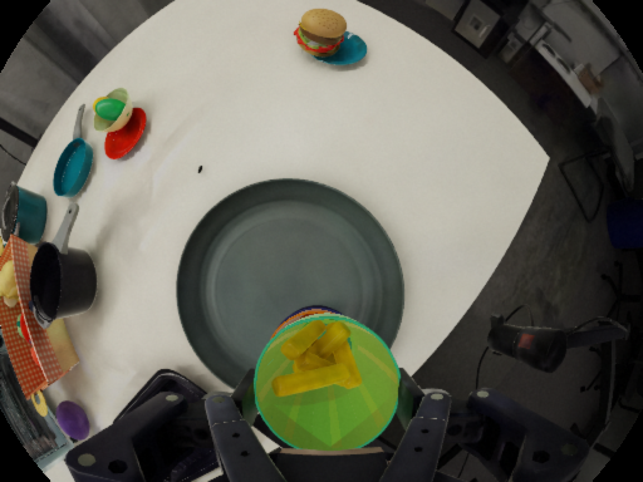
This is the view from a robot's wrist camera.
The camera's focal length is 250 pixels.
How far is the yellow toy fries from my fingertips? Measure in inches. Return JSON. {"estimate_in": 1.0}
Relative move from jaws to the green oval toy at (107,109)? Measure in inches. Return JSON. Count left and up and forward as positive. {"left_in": 12.9, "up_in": 11.5, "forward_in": 3.2}
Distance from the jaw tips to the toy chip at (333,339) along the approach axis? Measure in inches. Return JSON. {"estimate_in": 0.9}
